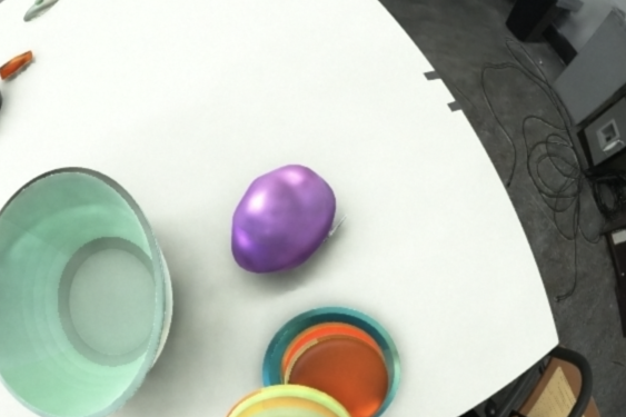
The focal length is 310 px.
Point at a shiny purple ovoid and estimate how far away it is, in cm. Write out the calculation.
Location: (271, 212)
Edge pixels: (237, 263), (322, 179)
Size in the image = √((322 − 237)² + (263 − 179)²) = 120 px
Actual size ≈ 7.6 cm
Depth = focal length × actual size / size in the image = 310 × 7.6 / 120 = 19.6 cm
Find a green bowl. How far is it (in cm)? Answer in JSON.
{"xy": [107, 315], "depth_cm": 21.8}
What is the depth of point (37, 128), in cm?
27.6
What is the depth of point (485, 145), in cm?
118.5
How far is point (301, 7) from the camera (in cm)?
32.9
